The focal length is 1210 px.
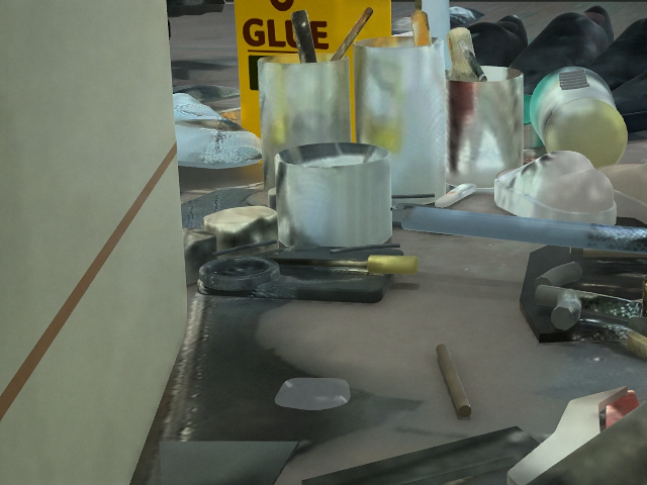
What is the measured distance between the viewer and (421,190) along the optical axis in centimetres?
97.0

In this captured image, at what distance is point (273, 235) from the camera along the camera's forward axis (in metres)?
0.851

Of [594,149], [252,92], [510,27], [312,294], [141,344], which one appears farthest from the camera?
[510,27]

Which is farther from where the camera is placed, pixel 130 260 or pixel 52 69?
pixel 130 260

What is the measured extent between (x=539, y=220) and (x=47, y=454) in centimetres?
45.1

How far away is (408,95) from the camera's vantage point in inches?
37.24

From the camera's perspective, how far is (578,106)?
1.017 metres

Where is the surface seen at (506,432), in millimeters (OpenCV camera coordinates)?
(84, 88, 557)

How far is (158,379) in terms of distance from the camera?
0.554 m

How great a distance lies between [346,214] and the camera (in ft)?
2.776

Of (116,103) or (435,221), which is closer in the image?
(116,103)

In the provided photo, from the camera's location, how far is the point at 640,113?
1225mm

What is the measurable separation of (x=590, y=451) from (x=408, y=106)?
597mm

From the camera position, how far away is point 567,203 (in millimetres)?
868

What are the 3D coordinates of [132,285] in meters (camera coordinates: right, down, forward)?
(-0.079, 0.018, 0.499)

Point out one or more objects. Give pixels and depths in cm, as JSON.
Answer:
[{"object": "glue pot", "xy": [294, 110], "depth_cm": 97.3}]

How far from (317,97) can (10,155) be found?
0.655m

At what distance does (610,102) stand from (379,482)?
623mm
